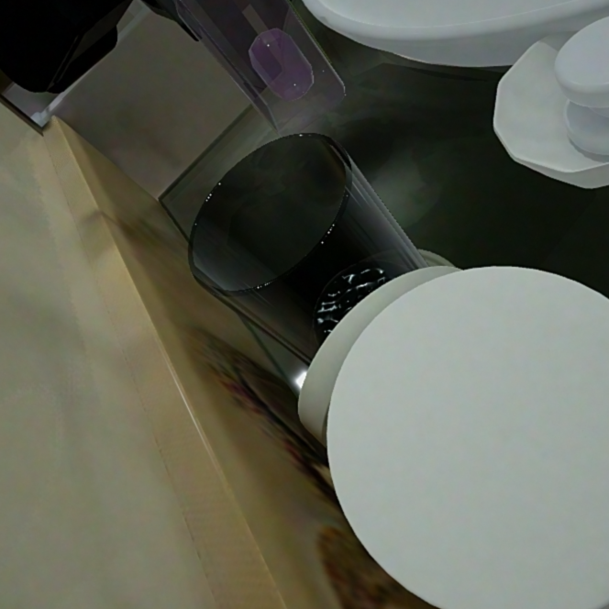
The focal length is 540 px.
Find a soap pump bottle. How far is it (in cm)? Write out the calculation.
Location: (262, 54)
Endpoints: (219, 65), (295, 9)
Span in pixels = sqrt((295 - 219)^2 + (65 - 9)^2) = 94 px
Physical span: about 4.4 cm
Depth = focal length * physical span / span in pixels = 540 * 4.4 / 94 = 25.3 cm
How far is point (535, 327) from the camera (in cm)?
12.9
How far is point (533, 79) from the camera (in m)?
0.257
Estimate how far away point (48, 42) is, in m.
0.505
